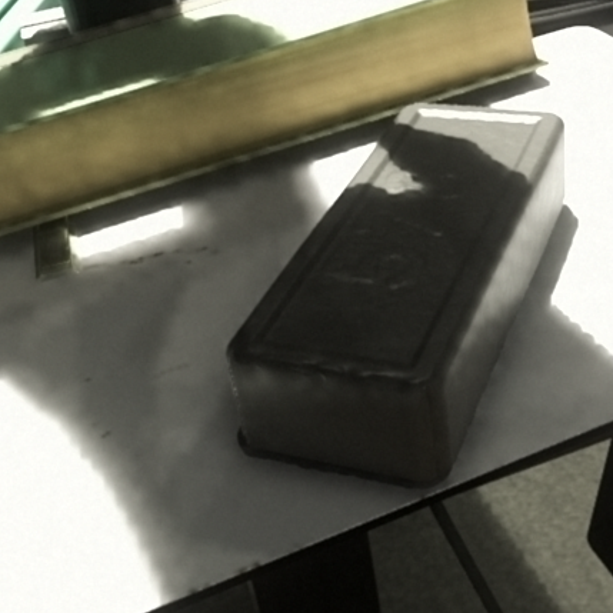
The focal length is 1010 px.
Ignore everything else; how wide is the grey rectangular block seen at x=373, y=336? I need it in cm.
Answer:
5.4
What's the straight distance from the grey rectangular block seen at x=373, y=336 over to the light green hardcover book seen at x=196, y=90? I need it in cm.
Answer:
14.7
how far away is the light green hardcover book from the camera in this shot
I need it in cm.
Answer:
33.0
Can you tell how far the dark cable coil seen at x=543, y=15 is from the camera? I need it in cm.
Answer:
57.6
